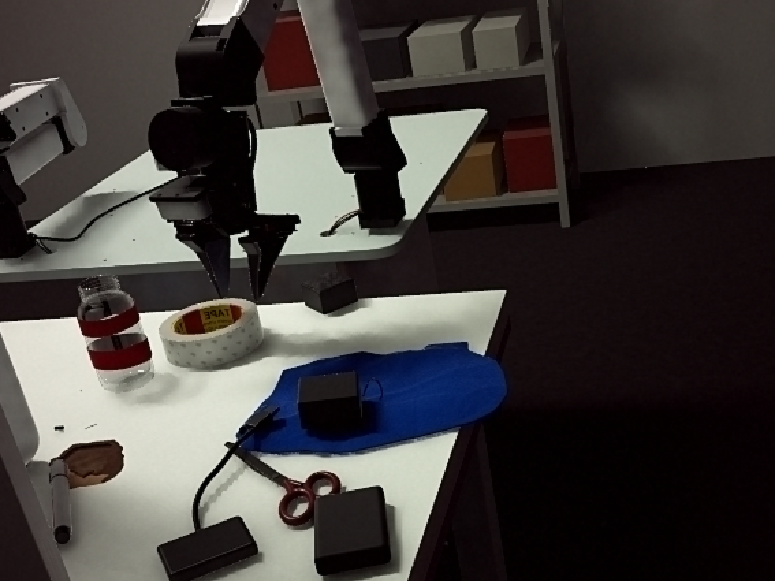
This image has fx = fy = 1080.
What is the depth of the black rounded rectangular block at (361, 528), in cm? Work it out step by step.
Physical size ≈ 5.9 cm
Edges: (314, 537), (388, 523)
Apparent size = √((388 − 314)² + (537 − 523)²) = 75 px
Depth = focal length × physical size ÷ apparent size = 1080 × 5.9 ÷ 75 = 85.0 cm
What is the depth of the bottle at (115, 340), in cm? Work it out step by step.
Physical size ≈ 12.8 cm
Edges: (94, 276), (132, 389)
Apparent size = √((132 − 94)² + (389 − 276)²) = 119 px
Depth = focal length × physical size ÷ apparent size = 1080 × 12.8 ÷ 119 = 116.2 cm
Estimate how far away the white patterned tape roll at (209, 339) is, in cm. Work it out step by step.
Physical size ≈ 11.3 cm
Edges: (162, 345), (260, 321)
Apparent size = √((260 − 162)² + (345 − 321)²) = 101 px
Depth = focal length × physical size ÷ apparent size = 1080 × 11.3 ÷ 101 = 120.8 cm
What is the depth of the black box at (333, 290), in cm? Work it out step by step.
Physical size ≈ 6.8 cm
Edges: (304, 302), (355, 282)
Apparent size = √((355 − 304)² + (302 − 282)²) = 55 px
Depth = focal length × physical size ÷ apparent size = 1080 × 6.8 ÷ 55 = 133.5 cm
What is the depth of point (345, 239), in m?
1.516
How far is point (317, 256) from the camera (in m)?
1.489
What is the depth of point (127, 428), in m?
1.111
